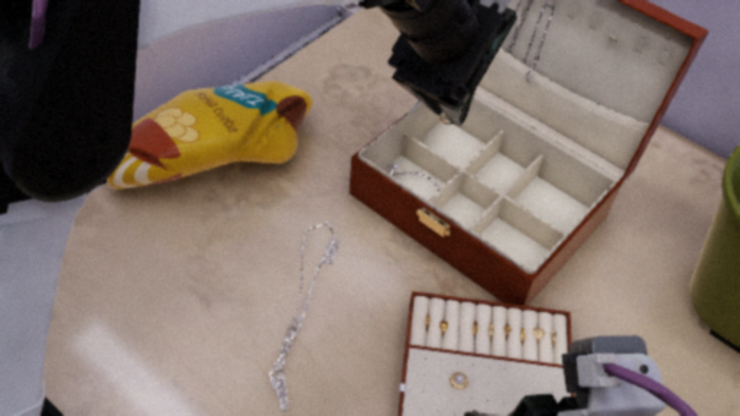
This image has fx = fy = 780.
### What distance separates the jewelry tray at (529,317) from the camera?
0.744 m or so.

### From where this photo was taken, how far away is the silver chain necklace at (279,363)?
It's about 0.721 m away.

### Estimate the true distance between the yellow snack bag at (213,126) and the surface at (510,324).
Roughly 0.354 m.

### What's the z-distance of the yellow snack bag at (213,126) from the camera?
It's about 0.795 m away.

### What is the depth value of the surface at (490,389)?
It's 0.692 m away.

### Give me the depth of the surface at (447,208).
0.849 m from the camera.

